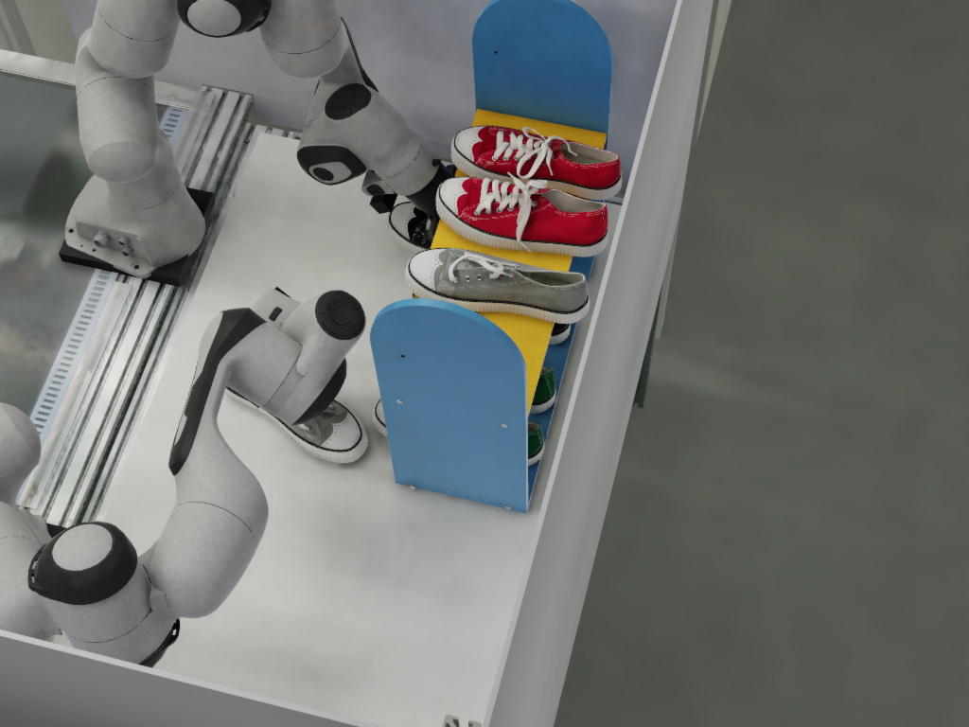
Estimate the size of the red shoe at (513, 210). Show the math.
True span ≈ 24.5 cm
Edges: (436, 202), (608, 222)
Span in the image = √((608 − 436)² + (222 − 202)²) = 173 px
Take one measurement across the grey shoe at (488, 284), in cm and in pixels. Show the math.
True span ≈ 25.6 cm
Edges: (406, 267), (589, 305)
Span in the image = √((589 − 406)² + (305 − 267)²) = 187 px
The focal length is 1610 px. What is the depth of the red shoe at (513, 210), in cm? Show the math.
Distance from the camera = focal length × true span ÷ span in the image = 1610 × 24.5 ÷ 173 = 228.0 cm
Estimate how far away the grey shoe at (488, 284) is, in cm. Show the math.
Distance from the camera = focal length × true span ÷ span in the image = 1610 × 25.6 ÷ 187 = 220.4 cm
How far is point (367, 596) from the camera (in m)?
2.32
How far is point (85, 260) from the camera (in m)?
2.58
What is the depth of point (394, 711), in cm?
223.8
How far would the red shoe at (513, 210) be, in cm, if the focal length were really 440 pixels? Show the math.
Distance from the camera = focal length × true span ÷ span in the image = 440 × 24.5 ÷ 173 = 62.3 cm
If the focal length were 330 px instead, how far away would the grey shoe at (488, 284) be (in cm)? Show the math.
Distance from the camera = focal length × true span ÷ span in the image = 330 × 25.6 ÷ 187 = 45.2 cm
